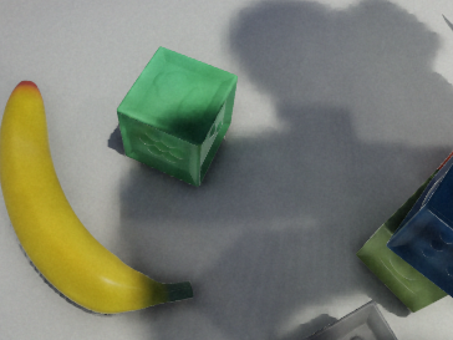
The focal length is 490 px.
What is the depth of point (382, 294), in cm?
28.3
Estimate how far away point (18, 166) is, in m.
0.259
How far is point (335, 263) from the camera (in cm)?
29.2
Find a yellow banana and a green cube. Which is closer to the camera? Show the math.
Yellow banana: pixel (130, 289), depth ≈ 23.8 cm
Green cube: pixel (177, 128), depth ≈ 27.0 cm
Depths: 23.8 < 27.0
Closer to the camera: yellow banana
